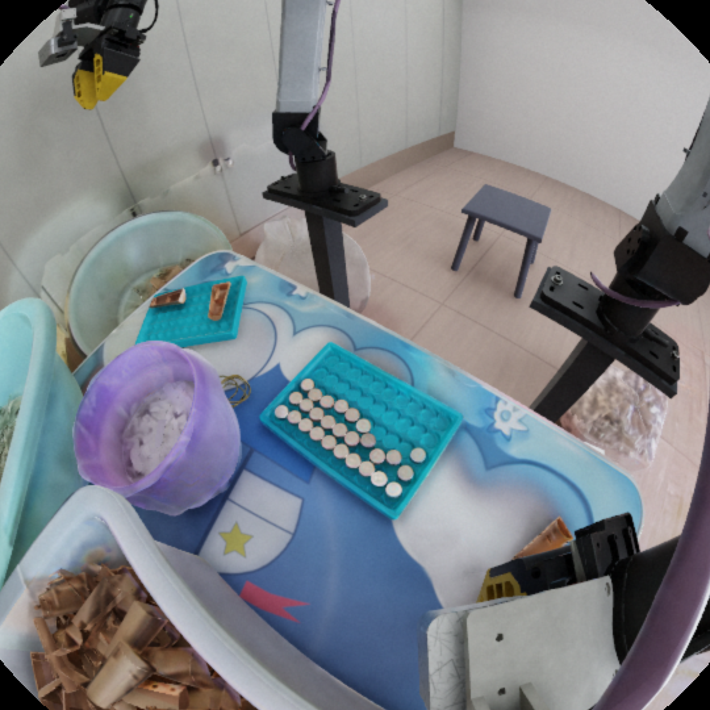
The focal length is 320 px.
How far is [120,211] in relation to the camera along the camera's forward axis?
70.9 centimetres

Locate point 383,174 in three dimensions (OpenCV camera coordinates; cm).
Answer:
(16.2, -104.4, 163.9)

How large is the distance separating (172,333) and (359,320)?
0.672ft

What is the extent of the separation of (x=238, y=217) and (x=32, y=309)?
101.6 centimetres

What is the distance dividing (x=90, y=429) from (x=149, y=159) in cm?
93.2

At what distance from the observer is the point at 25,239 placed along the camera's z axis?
0.49m

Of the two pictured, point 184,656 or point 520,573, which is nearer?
point 184,656

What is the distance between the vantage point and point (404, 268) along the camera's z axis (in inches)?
46.00

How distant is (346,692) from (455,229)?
151.3 centimetres

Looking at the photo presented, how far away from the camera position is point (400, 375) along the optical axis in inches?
10.65

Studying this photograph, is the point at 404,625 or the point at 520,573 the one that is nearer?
the point at 520,573

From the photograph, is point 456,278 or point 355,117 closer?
point 456,278

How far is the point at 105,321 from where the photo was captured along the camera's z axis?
19.84 inches

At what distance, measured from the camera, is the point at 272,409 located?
0.25 metres

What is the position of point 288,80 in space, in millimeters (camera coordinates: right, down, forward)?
(-85, -351, 297)

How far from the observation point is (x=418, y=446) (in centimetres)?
22.6

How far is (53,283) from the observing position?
623 millimetres
